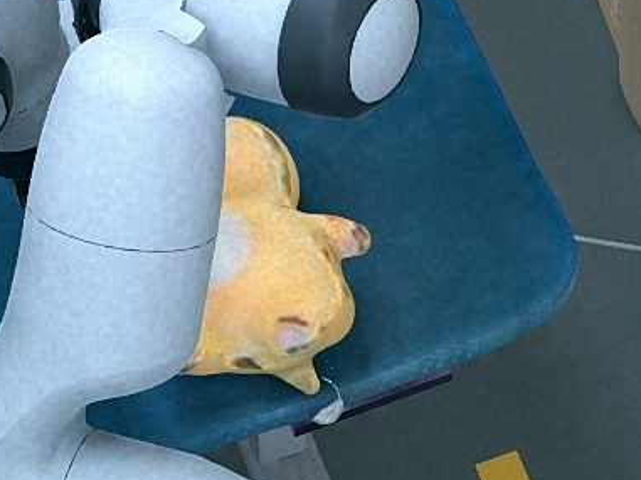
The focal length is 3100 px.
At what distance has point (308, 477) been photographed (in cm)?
301.8

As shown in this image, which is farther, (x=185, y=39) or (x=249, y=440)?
(x=249, y=440)

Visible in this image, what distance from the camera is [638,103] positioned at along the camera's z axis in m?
3.208

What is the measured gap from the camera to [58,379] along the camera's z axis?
1.749m

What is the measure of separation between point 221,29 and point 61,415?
9.38 inches

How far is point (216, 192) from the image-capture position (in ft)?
5.719

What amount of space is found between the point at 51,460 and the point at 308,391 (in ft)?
1.503

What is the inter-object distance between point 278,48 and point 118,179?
0.115 metres

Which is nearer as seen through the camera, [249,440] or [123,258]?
[123,258]

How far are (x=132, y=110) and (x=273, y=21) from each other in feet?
0.312

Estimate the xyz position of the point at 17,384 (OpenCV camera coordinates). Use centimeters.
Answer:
(-17.2, 8.2, 176.1)

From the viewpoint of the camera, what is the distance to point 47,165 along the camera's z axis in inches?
68.06

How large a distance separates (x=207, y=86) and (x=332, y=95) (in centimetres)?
7.0

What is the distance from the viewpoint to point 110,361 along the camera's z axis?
1741 mm

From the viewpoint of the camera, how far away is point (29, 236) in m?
1.749

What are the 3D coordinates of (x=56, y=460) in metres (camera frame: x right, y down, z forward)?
(-0.153, 0.127, 1.793)

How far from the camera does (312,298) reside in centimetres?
217.7

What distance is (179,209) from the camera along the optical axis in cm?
172.0

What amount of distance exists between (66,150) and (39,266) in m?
0.071

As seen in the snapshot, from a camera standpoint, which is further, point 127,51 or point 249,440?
point 249,440

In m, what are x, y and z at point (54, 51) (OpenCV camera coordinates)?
(-0.170, -0.121, 1.982)
